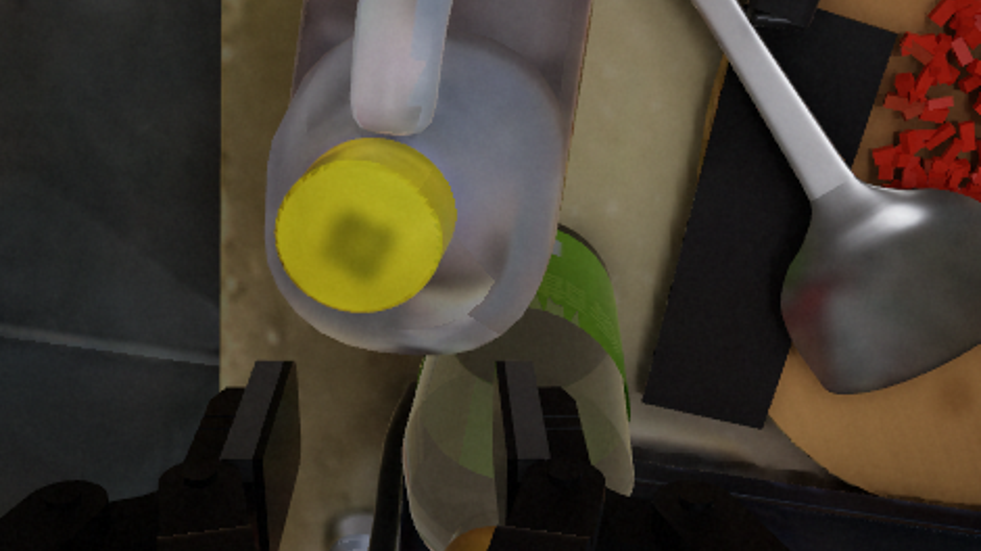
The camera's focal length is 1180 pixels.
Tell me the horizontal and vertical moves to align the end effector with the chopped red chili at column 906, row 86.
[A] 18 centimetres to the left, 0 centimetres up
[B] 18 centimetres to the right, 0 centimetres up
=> [B] 18 centimetres to the right, 0 centimetres up
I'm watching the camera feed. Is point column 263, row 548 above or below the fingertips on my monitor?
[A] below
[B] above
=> [A] below
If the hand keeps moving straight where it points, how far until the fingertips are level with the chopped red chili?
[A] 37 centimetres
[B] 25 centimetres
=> [B] 25 centimetres
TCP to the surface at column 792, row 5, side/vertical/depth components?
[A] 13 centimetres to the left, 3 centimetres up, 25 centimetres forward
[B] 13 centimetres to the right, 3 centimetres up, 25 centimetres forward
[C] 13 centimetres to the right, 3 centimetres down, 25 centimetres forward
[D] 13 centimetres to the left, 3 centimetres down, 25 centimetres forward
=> [B] 13 centimetres to the right, 3 centimetres up, 25 centimetres forward
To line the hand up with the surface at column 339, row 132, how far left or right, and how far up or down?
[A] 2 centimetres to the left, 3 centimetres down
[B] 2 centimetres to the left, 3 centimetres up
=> [B] 2 centimetres to the left, 3 centimetres up
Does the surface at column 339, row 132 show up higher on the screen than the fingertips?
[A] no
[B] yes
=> [B] yes
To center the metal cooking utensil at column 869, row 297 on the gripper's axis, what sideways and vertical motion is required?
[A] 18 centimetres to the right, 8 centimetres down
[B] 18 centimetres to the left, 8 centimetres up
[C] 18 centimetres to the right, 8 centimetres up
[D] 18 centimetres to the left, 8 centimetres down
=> [A] 18 centimetres to the right, 8 centimetres down
